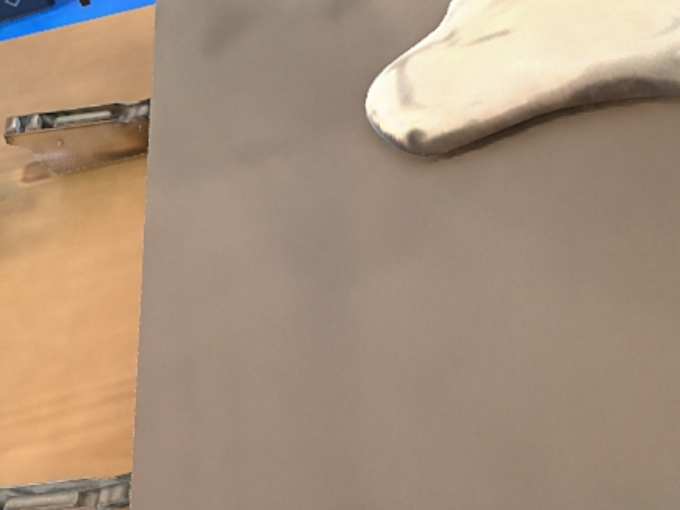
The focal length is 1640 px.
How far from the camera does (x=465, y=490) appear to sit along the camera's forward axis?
1.789 feet

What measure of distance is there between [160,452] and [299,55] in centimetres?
24.9

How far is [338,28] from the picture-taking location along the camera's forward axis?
0.777 m

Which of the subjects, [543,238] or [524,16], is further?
[524,16]

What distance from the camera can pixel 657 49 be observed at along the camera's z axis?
2.260 feet

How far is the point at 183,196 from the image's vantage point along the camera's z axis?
2.296 ft

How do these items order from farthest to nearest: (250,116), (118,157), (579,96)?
(118,157) → (250,116) → (579,96)

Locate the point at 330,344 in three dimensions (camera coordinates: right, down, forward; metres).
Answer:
(-0.004, 0.033, 0.611)

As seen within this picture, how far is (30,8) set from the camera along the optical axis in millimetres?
2176

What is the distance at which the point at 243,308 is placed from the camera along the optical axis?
63.6 centimetres

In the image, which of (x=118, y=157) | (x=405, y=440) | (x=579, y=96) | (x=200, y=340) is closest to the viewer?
(x=405, y=440)

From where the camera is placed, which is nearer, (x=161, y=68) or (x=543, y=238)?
(x=543, y=238)

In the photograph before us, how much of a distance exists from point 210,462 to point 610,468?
138 mm

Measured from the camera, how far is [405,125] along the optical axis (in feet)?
2.258

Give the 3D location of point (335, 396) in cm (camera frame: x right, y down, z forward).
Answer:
(-0.2, 5.1, 59.0)

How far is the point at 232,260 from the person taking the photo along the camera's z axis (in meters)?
0.660

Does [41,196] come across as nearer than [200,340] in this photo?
No

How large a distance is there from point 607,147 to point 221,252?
0.530 ft

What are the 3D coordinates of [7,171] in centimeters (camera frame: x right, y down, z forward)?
(-16.5, -4.1, 80.3)

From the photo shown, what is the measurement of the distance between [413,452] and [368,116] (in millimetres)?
196

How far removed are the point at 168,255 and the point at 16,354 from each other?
0.272 feet

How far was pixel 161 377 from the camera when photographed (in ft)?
2.018

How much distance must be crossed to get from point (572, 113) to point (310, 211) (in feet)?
0.387
